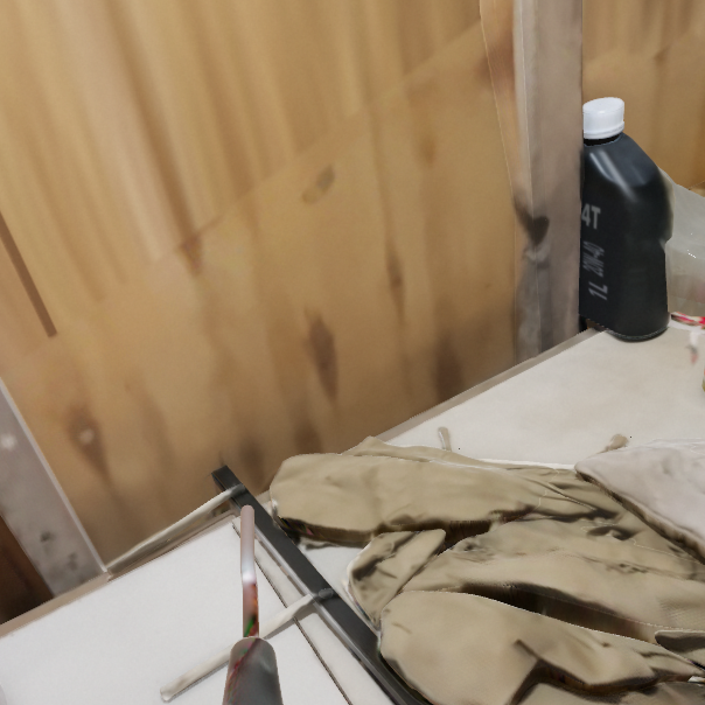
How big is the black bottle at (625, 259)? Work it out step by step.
Real span ≈ 20.0 cm
Edges: (623, 335), (630, 138)
Span in pixels = √((630 - 623)² + (335 - 138)²) = 197 px
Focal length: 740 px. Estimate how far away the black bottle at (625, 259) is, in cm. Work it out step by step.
Distance = focal length · real span / span in pixels = 740 · 20.0 / 197 = 75.1 cm
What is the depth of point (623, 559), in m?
0.55
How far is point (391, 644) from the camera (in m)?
0.55
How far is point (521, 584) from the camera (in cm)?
52.2
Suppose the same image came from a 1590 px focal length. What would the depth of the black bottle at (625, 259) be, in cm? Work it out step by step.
Distance = focal length · real span / span in pixels = 1590 · 20.0 / 197 = 161.4 cm
